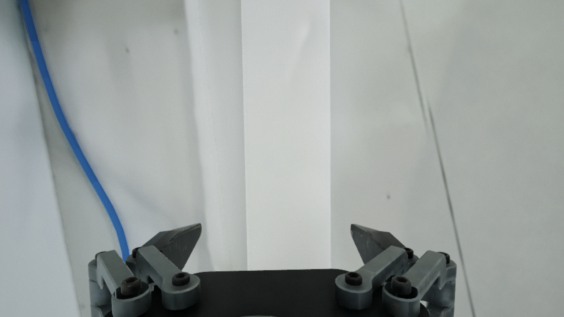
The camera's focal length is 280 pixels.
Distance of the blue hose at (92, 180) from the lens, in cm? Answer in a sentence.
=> It's about 37 cm away.
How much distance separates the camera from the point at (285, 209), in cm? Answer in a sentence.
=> It's about 32 cm away.
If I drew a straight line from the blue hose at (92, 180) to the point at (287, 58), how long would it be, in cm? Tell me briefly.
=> 30 cm or so.
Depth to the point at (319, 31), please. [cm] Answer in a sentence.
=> The camera is 31 cm from the point at (319, 31).
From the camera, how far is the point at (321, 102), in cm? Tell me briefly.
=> Close to 31 cm.
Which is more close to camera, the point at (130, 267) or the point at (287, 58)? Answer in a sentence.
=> The point at (130, 267) sits closer.
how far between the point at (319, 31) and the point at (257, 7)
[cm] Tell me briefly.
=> Around 8 cm, point to point.
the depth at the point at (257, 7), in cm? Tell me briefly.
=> Somewhere near 32 cm.
